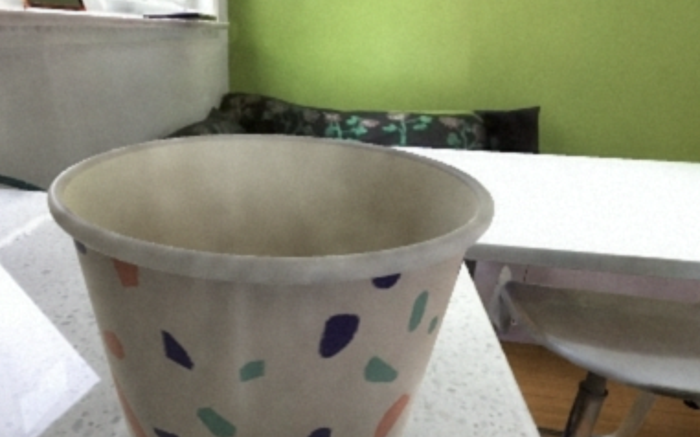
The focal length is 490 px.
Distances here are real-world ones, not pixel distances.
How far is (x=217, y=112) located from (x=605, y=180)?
4.062ft

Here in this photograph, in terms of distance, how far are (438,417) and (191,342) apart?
0.496ft

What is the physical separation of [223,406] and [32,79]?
948 mm

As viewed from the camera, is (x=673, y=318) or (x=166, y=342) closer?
(x=166, y=342)

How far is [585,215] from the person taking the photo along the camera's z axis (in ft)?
3.425

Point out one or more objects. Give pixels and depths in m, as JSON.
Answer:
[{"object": "stool", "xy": [693, 347], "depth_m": 0.994}, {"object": "speckled paper cup", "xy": [232, 252], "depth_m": 0.149}]

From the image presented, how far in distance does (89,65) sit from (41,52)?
0.168m

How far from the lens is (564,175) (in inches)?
52.72

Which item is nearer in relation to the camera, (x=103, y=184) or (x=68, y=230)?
(x=68, y=230)

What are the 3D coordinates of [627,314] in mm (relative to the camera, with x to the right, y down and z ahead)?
(535, 196, 1090)

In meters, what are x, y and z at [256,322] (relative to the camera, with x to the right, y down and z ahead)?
(-0.014, 0.015, 0.071)

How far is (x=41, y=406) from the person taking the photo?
0.567ft

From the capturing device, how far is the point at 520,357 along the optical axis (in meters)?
1.869

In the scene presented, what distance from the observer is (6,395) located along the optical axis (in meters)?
0.175

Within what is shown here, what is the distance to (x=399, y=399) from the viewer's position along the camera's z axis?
0.095m

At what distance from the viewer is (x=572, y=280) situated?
1.823m

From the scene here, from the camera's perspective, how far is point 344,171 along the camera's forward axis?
14.4 cm

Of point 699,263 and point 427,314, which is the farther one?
point 699,263
